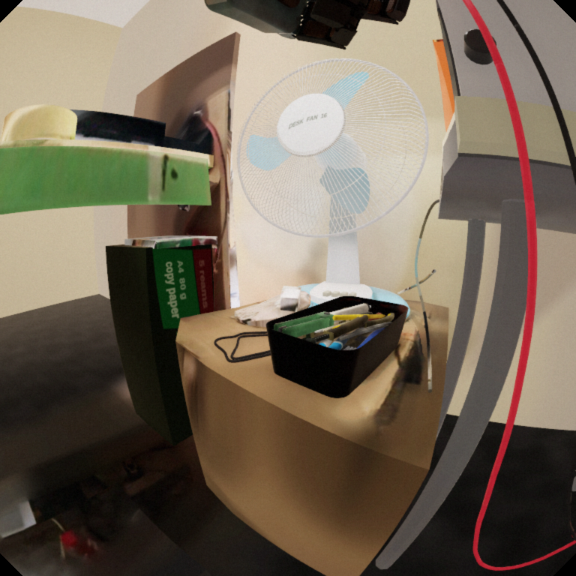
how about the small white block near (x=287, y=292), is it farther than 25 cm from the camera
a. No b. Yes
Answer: b.
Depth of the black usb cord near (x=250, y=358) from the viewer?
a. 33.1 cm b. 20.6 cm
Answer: a.
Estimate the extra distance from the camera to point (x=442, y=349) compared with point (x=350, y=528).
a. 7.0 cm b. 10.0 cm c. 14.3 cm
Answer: c.
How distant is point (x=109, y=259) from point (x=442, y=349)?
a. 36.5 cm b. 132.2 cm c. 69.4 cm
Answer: c.
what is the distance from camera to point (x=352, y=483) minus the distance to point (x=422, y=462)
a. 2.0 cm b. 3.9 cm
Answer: b.
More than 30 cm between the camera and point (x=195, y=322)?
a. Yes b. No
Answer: a.
